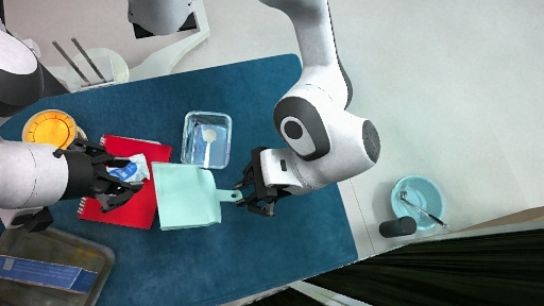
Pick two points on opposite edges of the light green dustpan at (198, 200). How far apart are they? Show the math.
Physical span ≈ 12.1 cm
Endpoints: (195, 164), (201, 226)
Span in pixels = √((201 - 195)² + (226 - 164)²) = 62 px
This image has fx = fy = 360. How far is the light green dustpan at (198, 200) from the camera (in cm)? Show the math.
Depth = focal length × physical span / span in pixels = 360 × 12.1 / 62 = 70.3 cm
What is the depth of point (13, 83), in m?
0.38
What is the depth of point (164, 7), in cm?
91.6
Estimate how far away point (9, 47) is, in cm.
38.9
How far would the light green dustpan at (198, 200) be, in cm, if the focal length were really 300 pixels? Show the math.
Depth = focal length × physical span / span in pixels = 300 × 12.1 / 62 = 58.5 cm
